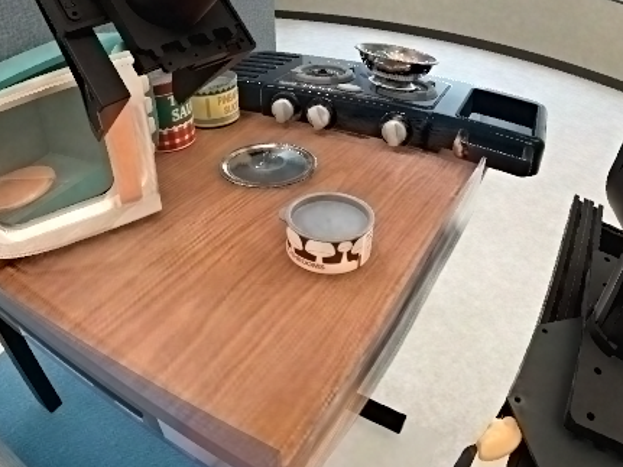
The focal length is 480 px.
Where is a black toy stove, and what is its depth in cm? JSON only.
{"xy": [443, 100], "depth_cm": 50.6}
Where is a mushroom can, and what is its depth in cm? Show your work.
Pixel: (328, 253)
Edge pixels: (286, 247), (369, 252)
Size in pixels = sqrt((369 - 286)^2 + (252 - 247)^2) = 83 px
True size ≈ 6.2 cm
Distance from the camera = focal length * true size / size in pixels = 480 * 6.2 / 83 = 35.9 cm
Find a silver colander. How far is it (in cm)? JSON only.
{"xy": [417, 65], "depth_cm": 46.0}
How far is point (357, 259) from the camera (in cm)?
34.2
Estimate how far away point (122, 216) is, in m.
0.391
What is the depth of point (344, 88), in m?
0.520
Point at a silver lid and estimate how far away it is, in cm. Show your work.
Pixel: (289, 161)
Edge pixels: (218, 165), (316, 165)
Size in pixels = 316 - 218 = 98 px
True size ≈ 10.0 cm
Distance from the camera = focal length * true size / size in pixels = 480 * 10.0 / 98 = 49.0 cm
